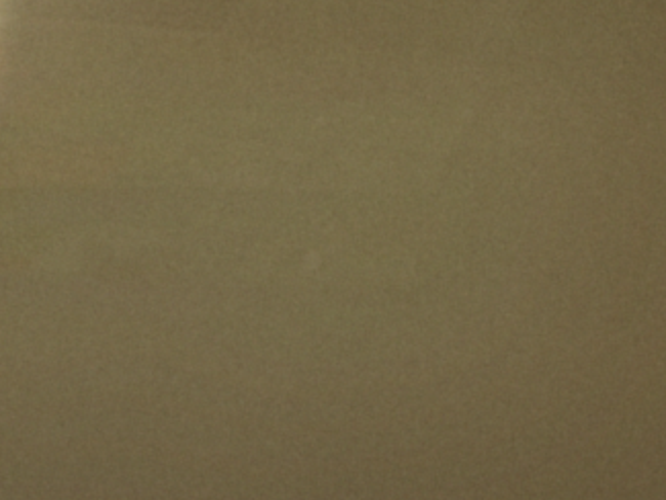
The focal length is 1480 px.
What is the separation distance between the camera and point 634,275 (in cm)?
12.0

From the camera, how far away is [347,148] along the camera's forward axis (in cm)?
12.5

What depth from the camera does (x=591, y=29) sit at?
0.437ft

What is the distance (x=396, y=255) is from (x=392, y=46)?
0.072ft

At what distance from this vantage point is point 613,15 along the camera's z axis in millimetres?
134

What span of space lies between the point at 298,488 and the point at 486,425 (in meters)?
0.015

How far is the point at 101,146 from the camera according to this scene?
12.5 centimetres

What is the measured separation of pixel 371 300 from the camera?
0.118m

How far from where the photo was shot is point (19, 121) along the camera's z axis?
4.96 inches

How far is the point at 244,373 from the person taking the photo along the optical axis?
114mm

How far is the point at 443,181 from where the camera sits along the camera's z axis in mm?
124

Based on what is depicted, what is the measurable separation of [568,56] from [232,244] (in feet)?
0.117

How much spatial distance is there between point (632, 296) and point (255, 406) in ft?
0.103

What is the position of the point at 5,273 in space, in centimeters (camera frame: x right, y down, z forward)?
(-2.6, 0.2, 11.8)

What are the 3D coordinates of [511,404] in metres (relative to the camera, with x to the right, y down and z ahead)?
(0.014, 0.012, 0.113)

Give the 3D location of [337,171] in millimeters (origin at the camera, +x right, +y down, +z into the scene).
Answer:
(0, -7, 124)
